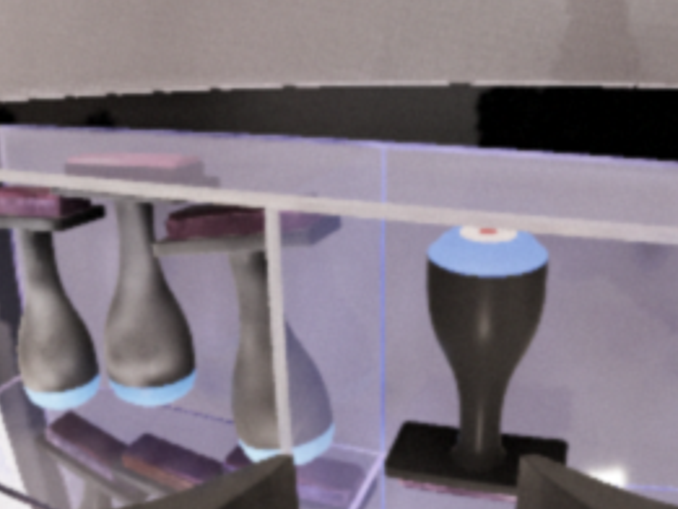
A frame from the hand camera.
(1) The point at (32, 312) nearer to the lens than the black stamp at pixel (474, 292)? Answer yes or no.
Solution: No.
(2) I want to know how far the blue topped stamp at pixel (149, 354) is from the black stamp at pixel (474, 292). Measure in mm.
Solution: 79 mm.
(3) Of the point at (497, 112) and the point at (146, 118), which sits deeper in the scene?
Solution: The point at (146, 118).
